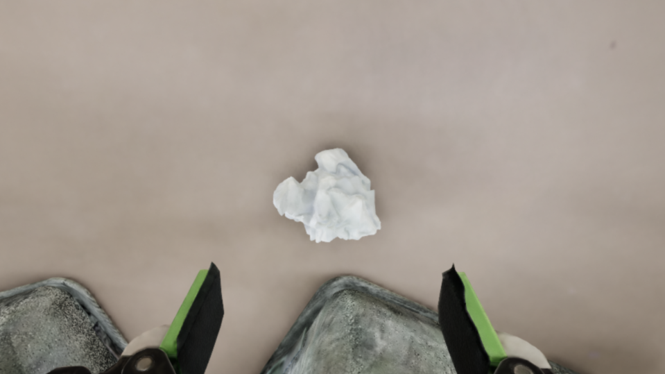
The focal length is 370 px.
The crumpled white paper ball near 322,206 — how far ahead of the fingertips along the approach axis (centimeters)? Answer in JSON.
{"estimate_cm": 4}
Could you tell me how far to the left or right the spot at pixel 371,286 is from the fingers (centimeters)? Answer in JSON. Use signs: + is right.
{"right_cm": 3}
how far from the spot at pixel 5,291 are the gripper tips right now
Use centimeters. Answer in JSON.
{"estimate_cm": 28}
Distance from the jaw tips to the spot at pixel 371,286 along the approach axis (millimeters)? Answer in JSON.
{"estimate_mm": 82}
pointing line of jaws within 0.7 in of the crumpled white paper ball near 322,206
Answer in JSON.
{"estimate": true}
